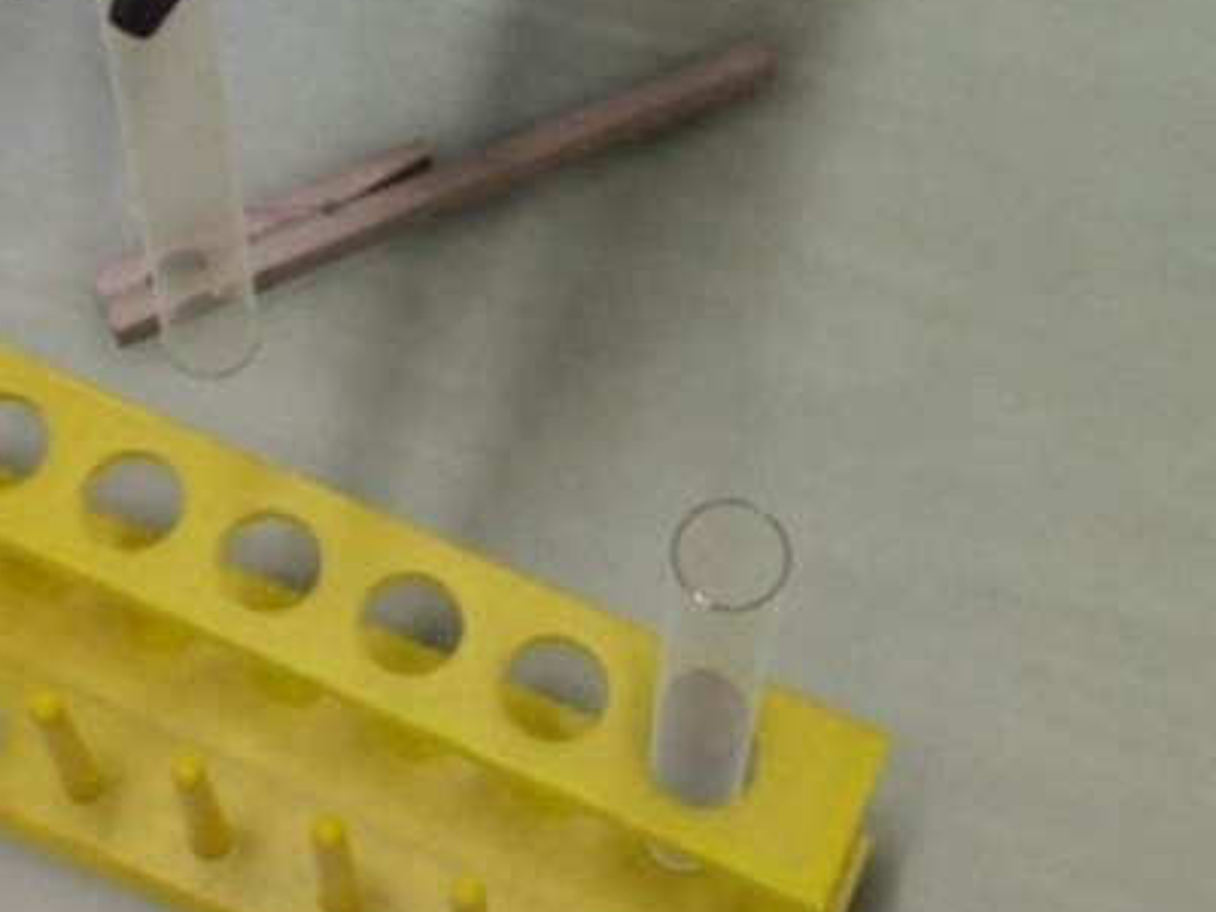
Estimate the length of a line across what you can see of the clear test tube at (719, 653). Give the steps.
Actual size ~ 1.9 cm
Edges: (662, 647), (768, 659)
Size in pixels = sqrt((768 - 662)**2 + (659 - 647)**2) = 107 px
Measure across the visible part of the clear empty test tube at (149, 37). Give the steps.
Actual size ~ 1.9 cm
Edges: (106, 44), (218, 28)
Size in pixels = sqrt((218 - 106)**2 + (44 - 28)**2) = 113 px
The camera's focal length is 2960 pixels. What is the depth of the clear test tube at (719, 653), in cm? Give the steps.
Distance = focal length * actual size / size in pixels = 2960 * 1.9 / 107 = 52.6 cm
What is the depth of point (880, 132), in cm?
74.9
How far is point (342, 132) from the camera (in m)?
0.761
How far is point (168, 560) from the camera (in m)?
0.623
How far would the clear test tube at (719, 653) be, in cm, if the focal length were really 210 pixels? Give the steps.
Distance = focal length * actual size / size in pixels = 210 * 1.9 / 107 = 3.7 cm
